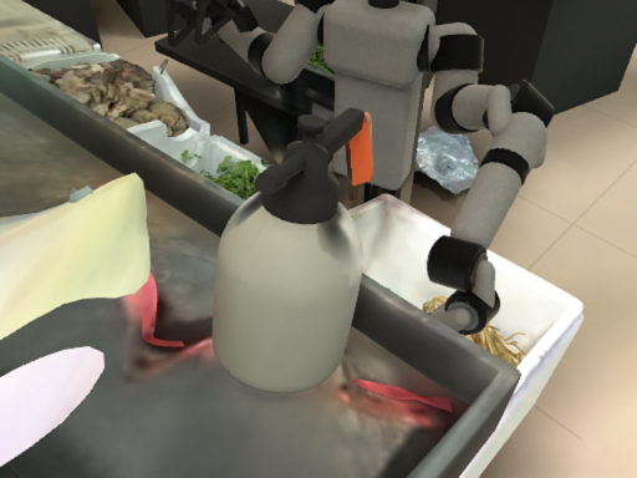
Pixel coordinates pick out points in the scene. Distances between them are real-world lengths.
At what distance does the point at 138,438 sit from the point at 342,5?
899mm

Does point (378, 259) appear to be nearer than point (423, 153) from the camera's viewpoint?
Yes

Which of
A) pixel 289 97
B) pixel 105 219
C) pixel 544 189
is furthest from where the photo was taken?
pixel 544 189

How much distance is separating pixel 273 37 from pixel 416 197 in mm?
1363

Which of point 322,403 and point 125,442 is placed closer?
point 125,442

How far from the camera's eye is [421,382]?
61.3cm

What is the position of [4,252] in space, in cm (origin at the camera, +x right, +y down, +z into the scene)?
(-19.8, 0.8, 39.0)

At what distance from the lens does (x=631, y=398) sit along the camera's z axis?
6.072 ft

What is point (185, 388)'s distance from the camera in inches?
22.25

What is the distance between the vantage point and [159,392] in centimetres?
55.7

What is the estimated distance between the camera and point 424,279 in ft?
3.812

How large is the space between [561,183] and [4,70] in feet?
7.185

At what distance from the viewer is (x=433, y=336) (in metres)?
0.603

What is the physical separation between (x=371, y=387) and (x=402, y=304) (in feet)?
0.302

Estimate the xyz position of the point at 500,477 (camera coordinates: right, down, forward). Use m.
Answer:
(0.495, 0.647, 1.681)

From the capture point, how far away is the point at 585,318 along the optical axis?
2067 millimetres

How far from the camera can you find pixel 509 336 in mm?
1067

